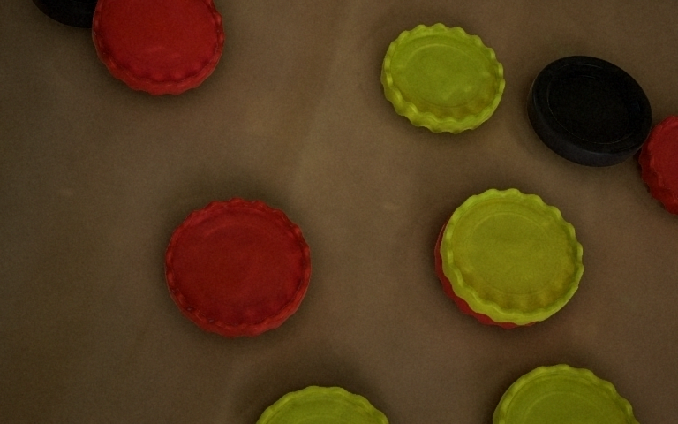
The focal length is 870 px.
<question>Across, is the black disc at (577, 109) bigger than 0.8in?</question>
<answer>yes</answer>
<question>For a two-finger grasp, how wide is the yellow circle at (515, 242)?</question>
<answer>1.2in</answer>
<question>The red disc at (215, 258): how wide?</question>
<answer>1.2in</answer>
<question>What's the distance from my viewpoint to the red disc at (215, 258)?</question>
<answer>7.4in</answer>
